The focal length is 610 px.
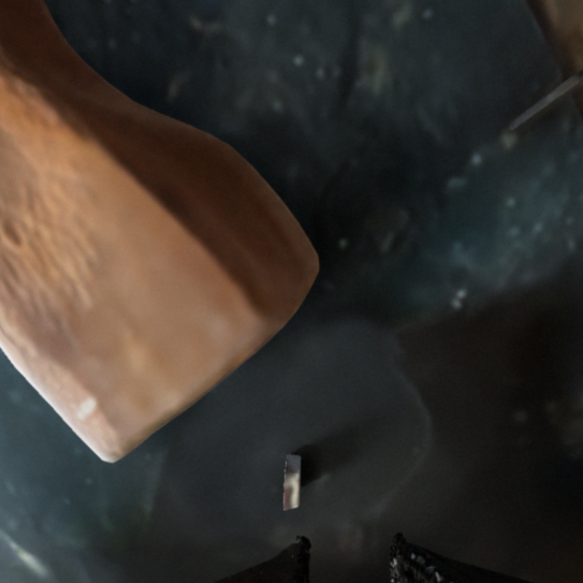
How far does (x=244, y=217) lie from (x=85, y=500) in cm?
17.0

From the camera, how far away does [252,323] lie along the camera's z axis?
0.149 metres

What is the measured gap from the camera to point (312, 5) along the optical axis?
0.194 metres

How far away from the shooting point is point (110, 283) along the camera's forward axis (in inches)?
6.03

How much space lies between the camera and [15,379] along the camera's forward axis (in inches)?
9.63

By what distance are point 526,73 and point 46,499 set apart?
0.252 meters

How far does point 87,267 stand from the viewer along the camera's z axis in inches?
6.05

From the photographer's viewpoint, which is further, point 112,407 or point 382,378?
point 382,378

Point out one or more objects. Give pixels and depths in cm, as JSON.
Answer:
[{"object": "wooden mallet", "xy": [117, 340], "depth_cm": 15.7}]

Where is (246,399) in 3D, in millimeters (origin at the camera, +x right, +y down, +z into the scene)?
(-18, 43, 240)

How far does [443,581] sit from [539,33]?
0.164 meters

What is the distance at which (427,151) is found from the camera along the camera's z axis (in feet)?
0.677

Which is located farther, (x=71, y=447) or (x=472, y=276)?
(x=71, y=447)

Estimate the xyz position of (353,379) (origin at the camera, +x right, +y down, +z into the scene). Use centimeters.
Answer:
(2.4, 3.4, 23.4)

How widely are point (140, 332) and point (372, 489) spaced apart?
14.0 cm

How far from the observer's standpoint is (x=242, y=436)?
9.69 inches

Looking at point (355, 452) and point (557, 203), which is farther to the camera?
point (355, 452)

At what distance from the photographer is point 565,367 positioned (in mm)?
227
